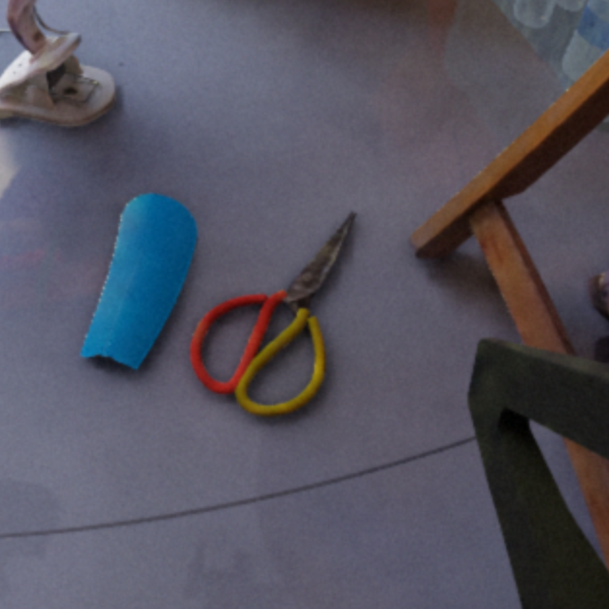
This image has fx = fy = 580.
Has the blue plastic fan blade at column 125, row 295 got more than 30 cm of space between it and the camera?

yes

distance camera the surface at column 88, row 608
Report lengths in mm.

356 mm

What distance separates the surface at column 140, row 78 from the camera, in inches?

23.1 in

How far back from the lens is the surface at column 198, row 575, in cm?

37.7 cm

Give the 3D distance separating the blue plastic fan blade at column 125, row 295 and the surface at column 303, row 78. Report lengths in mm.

321 mm

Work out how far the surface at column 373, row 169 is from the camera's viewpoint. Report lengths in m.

0.550 m

